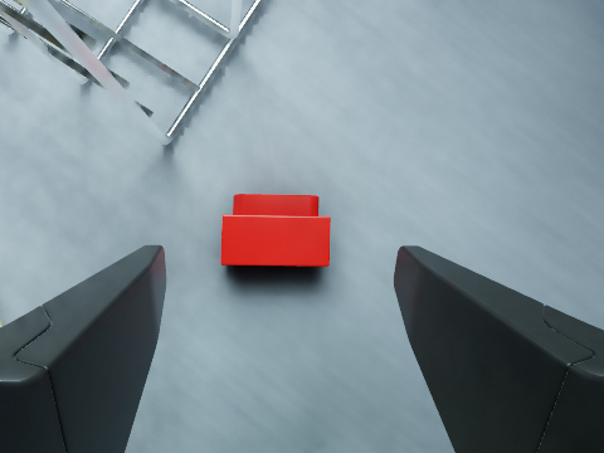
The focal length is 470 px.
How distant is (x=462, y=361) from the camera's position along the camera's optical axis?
0.082 metres

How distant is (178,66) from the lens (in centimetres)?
15.6

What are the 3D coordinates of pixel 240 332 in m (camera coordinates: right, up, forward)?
(-0.020, -0.035, 0.155)

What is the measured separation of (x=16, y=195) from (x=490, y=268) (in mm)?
159

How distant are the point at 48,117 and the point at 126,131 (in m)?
0.026

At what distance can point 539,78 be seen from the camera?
0.171 meters

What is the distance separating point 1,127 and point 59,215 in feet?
0.114

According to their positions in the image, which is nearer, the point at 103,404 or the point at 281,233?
the point at 103,404

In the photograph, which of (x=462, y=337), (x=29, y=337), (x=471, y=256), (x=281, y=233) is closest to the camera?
(x=29, y=337)

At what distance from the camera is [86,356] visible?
63 millimetres

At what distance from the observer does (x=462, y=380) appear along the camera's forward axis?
0.083m

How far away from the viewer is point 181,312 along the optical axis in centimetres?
15.3

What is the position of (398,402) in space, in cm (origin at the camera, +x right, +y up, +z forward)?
(3.1, -5.8, 16.0)

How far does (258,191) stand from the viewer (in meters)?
0.157

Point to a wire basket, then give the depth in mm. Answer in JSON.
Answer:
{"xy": [53, 29], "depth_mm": 64}

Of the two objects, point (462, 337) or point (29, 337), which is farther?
point (462, 337)

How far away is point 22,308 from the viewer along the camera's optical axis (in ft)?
0.481
